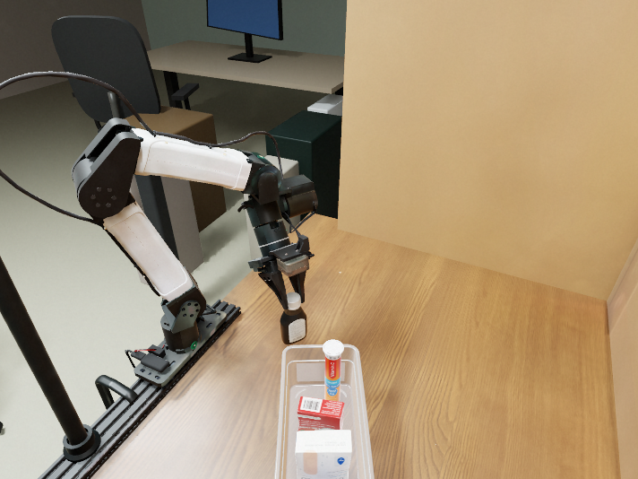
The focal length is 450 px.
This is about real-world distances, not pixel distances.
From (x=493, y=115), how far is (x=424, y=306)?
44.2 cm

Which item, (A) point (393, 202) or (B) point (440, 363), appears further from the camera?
(A) point (393, 202)

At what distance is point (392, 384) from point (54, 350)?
163.7cm

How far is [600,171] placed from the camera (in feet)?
2.980

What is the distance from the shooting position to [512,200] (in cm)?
101.8

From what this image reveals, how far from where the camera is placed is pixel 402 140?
1.069 metres

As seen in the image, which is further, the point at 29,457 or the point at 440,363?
the point at 29,457

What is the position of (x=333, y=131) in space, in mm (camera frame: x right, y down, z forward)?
(76, -557, 2307)

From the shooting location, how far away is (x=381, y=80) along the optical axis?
1.025 metres

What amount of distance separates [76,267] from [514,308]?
7.129ft

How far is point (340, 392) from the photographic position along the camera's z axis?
794 millimetres

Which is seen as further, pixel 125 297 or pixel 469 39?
pixel 125 297

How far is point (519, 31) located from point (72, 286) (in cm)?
220.2

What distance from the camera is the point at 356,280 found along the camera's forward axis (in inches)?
43.05

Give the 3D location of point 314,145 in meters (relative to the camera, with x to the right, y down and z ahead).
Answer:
(-0.019, -0.449, 2.143)

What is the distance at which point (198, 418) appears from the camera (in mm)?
783

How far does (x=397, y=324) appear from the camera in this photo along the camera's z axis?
96.9 cm
